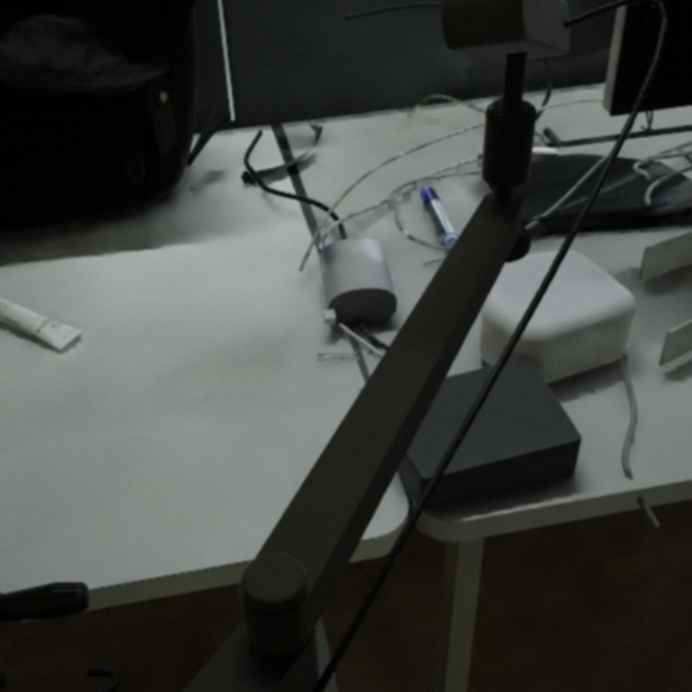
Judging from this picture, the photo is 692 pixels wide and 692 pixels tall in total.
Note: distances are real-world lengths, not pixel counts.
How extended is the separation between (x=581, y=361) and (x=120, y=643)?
38.60 inches

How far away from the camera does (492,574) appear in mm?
1578

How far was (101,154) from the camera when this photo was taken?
1.058 meters

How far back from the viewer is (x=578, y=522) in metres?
1.665

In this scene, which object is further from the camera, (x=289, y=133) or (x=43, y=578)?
(x=289, y=133)

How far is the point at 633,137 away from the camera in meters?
1.256

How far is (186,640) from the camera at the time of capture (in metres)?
1.486

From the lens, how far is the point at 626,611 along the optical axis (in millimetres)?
1511

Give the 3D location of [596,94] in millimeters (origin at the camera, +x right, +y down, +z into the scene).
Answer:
(362, -363, 1371)

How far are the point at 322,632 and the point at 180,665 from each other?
22.19 inches

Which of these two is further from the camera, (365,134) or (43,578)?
(365,134)

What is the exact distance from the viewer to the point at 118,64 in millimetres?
994

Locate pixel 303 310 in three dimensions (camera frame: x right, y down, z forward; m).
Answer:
(-0.044, -0.036, 0.967)

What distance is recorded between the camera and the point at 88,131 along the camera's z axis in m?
1.041

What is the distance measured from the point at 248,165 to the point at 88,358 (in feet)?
1.349

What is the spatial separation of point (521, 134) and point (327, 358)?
0.409 m

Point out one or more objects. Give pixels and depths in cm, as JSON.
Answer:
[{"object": "white tube", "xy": [5, 307], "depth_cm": 95.0}, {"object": "marker", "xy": [430, 192], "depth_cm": 111.8}]

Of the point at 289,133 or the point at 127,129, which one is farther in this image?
the point at 289,133
